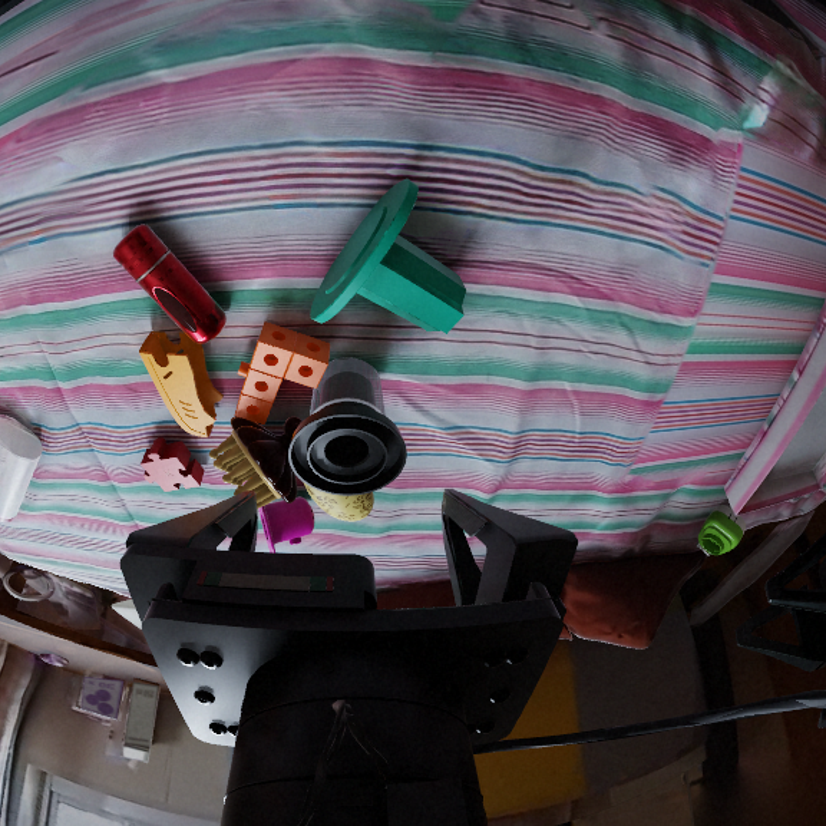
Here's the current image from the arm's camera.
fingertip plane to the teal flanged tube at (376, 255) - 0.019 m
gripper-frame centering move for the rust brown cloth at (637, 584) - right 0.337 m, down 0.227 m
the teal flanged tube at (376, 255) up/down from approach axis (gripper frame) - up 0.106 m
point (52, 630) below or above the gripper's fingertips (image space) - below
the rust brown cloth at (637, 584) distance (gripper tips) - 0.433 m
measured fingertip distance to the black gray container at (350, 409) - 0.046 m
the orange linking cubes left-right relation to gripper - left
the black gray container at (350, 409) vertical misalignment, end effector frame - up 0.035 m
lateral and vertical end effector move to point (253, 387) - left 0.056 m, up 0.032 m
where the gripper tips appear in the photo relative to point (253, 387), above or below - below
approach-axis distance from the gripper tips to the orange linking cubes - 0.080 m
